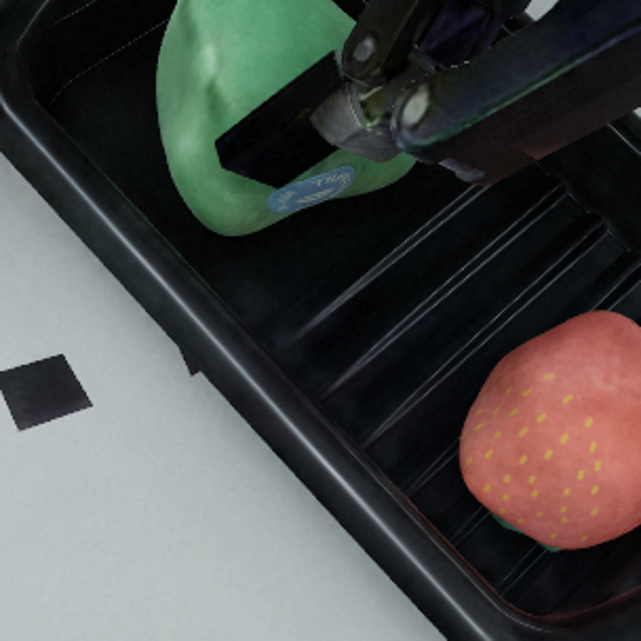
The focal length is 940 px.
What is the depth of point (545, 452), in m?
0.216
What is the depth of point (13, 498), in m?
0.242
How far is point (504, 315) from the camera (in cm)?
27.6
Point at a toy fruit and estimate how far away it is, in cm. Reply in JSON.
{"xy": [530, 450], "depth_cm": 21.8}
